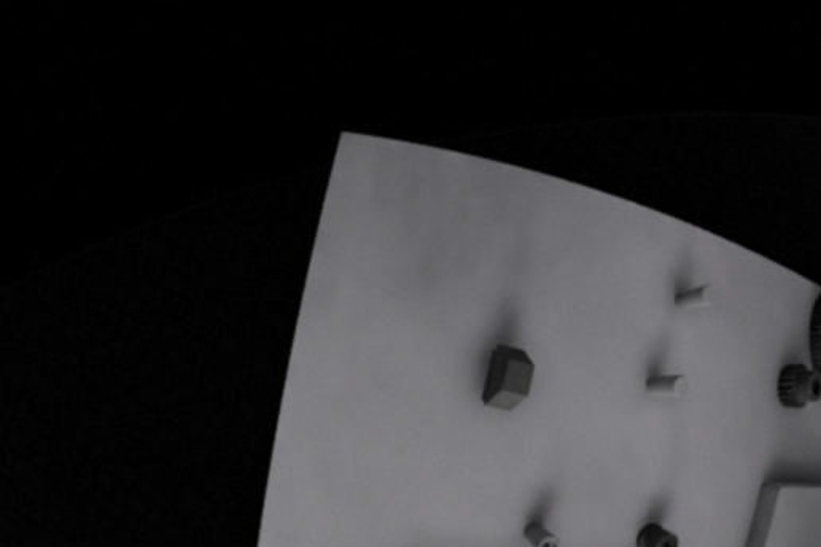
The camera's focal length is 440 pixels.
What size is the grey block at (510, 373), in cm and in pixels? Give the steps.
Real size ≈ 2.0 cm
Opposite edges: (502, 408), (516, 348)
Size in the image = √((516 − 502)² + (408 − 348)²) = 62 px
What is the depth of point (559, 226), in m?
0.158
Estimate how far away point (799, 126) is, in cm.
17.2
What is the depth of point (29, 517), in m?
0.154
